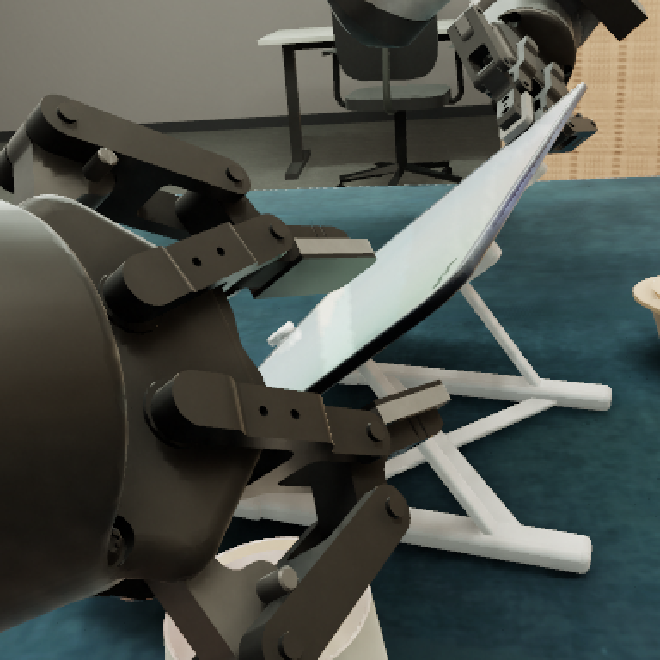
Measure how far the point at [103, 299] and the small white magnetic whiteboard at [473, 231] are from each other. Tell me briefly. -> They're about 15.2 cm apart.
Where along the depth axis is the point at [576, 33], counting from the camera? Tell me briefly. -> Looks like 60.4 cm.
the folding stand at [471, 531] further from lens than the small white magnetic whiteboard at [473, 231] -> yes
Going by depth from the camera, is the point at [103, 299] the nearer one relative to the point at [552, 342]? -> yes
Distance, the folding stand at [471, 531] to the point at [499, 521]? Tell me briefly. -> That's roughly 1.6 cm.
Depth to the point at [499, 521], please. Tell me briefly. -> Depth: 37.9 cm.
